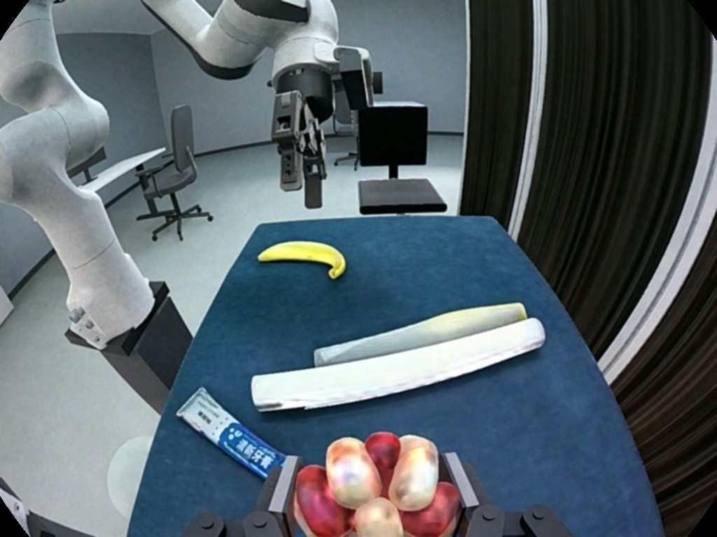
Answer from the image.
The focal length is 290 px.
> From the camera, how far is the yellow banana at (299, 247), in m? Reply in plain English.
Along the camera's viewing axis, the yellow banana at (299, 247) is 0.541 m out.
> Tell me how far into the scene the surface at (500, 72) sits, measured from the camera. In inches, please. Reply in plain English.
The surface at (500, 72) is at a depth of 29.0 in.
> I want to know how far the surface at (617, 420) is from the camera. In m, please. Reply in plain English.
The camera is separated from the surface at (617, 420) by 0.235 m.
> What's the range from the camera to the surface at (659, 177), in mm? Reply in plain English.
In camera coordinates, the surface at (659, 177) has a depth of 284 mm.
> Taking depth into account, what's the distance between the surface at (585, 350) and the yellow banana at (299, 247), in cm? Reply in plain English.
Measured point to point, the surface at (585, 350) and the yellow banana at (299, 247) are 52.3 cm apart.
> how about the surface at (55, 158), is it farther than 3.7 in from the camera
Yes.
